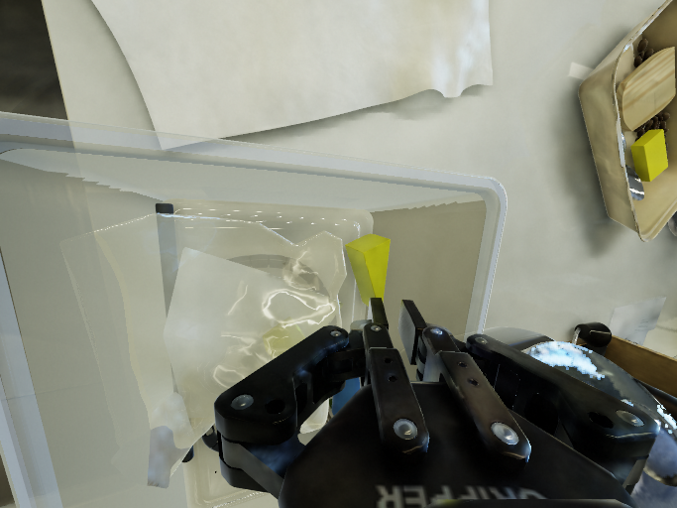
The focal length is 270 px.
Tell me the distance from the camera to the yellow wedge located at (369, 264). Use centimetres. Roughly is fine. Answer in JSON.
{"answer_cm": 20}

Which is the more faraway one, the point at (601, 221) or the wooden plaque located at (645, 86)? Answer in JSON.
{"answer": "point at (601, 221)"}

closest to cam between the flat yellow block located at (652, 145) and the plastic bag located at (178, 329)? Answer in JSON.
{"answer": "plastic bag"}

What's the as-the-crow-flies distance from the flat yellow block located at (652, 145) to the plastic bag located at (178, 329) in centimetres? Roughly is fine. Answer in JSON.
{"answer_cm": 54}

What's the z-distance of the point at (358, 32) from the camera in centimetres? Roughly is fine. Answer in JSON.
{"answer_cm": 19}

